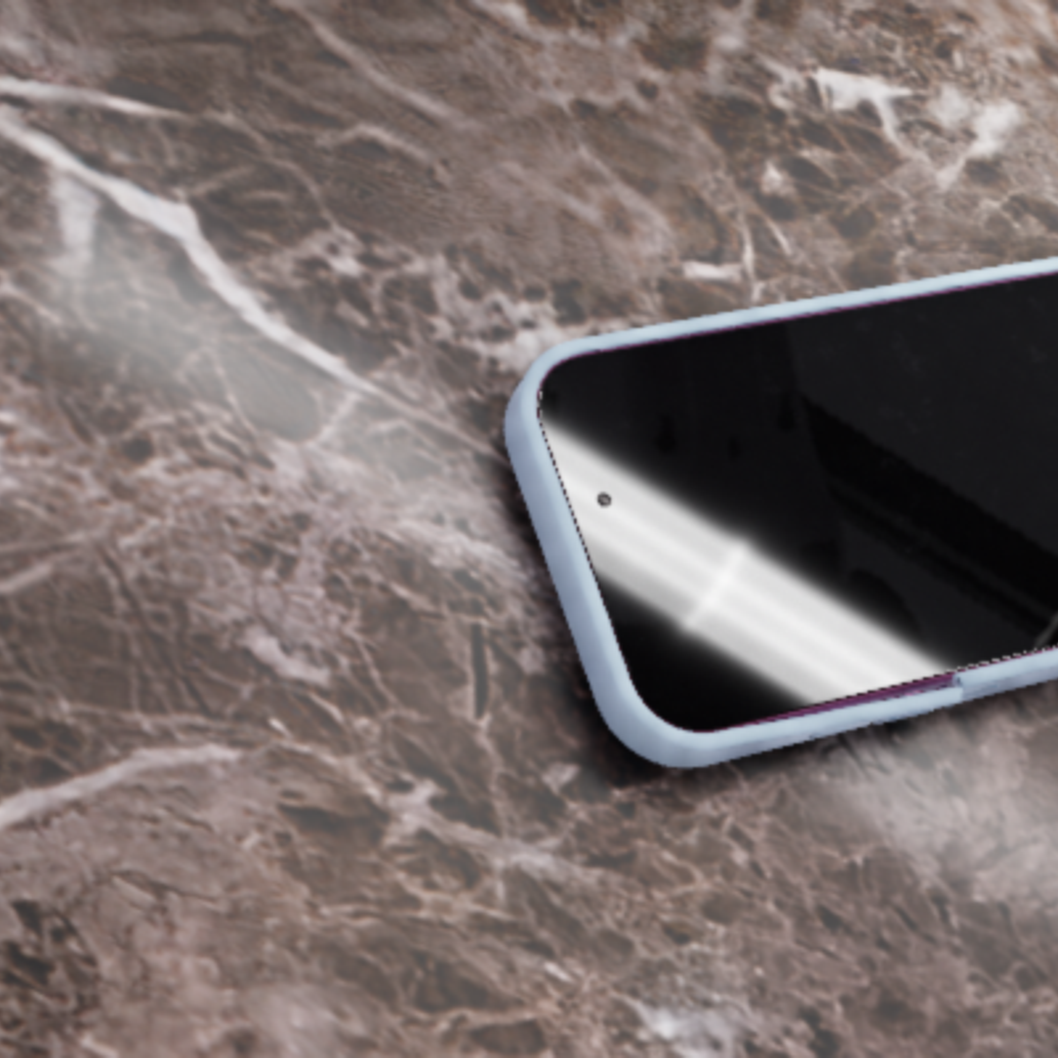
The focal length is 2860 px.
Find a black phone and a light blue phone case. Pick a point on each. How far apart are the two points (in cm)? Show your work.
Black phone: at (839, 501), depth ≈ 49.4 cm
Light blue phone case: at (554, 527), depth ≈ 47.4 cm
Difference across the image ≈ 4.8 cm
Depth difference = 49.4 - 47.4 = 2.0 cm
Total distance = √(difference across the image² + depth difference²) = √(4.8² + 2.0²) = 5.2 cm
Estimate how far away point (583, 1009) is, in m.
0.451
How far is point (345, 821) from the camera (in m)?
0.451
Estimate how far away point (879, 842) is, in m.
0.483
